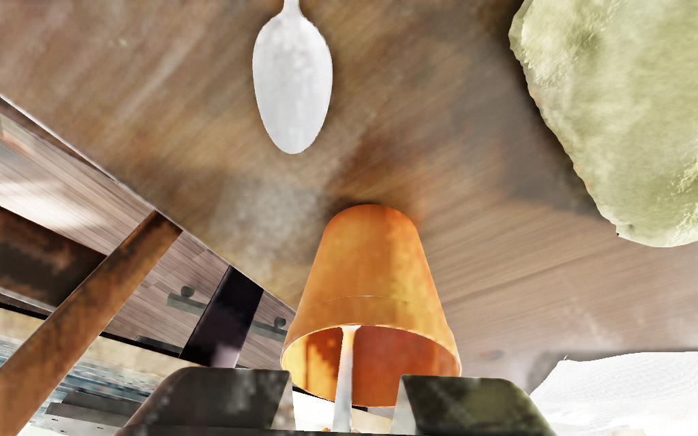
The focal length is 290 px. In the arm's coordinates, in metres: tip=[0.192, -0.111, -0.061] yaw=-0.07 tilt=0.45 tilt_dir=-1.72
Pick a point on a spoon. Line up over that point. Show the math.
Spoon: at (301, 47)
Going straight down, the gripper lands at: (344, 361)
Error right in the image ≈ -0.027 m
Error up in the image ≈ 0.143 m
Image right, in the arm's axes = (cos(yaw), sin(yaw)) = (cos(-0.07), sin(-0.07)) = (0.998, -0.070)
Image up, in the arm's axes = (-sin(yaw), cos(yaw)) = (0.070, 0.998)
Move = error right · image right + error up · image up = -0.027 · (0.998, -0.070) + 0.143 · (0.070, 0.998) = (-0.017, 0.145) m
Target = tip + move = (0.192, -0.111) + (-0.017, 0.145) = (0.175, 0.034) m
Length of the move = √((-0.017)² + 0.145²) = 0.146 m
Lined up to begin with (within 0.02 m)? 0.146 ≥ 0.02, so no
